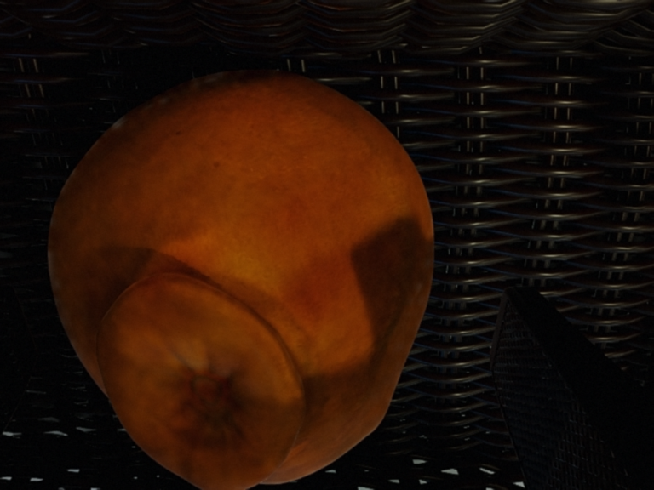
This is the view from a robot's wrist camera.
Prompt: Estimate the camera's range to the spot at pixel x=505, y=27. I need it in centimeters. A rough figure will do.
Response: 12

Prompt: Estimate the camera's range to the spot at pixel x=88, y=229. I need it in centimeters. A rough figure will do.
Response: 10

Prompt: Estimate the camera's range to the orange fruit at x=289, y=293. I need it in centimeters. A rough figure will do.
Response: 10

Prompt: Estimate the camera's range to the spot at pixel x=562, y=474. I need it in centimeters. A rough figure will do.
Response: 9

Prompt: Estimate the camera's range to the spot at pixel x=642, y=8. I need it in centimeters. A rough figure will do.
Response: 11

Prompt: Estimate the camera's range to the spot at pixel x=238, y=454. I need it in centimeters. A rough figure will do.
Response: 9

